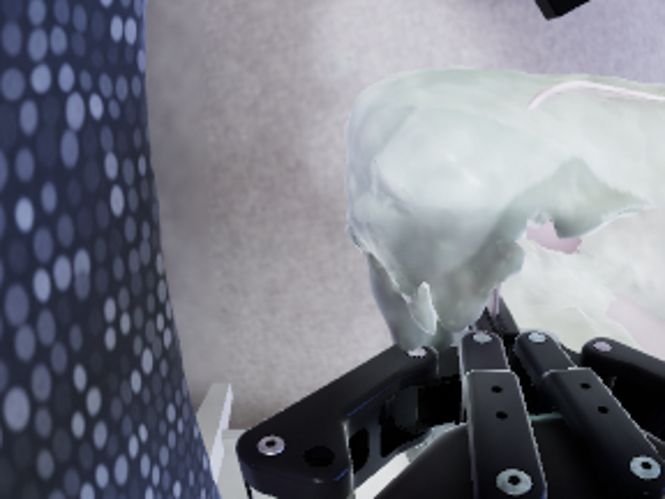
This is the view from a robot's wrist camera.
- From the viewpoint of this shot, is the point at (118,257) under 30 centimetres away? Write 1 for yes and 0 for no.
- 1
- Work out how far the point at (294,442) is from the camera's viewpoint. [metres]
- Roughly 0.083 metres.
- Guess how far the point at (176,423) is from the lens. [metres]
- Roughly 0.188 metres.
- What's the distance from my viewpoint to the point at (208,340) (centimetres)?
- Roughly 52.7 centimetres.
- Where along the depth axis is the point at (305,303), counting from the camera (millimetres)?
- Roughly 512 millimetres.
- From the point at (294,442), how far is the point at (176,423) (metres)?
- Roughly 0.129 metres.
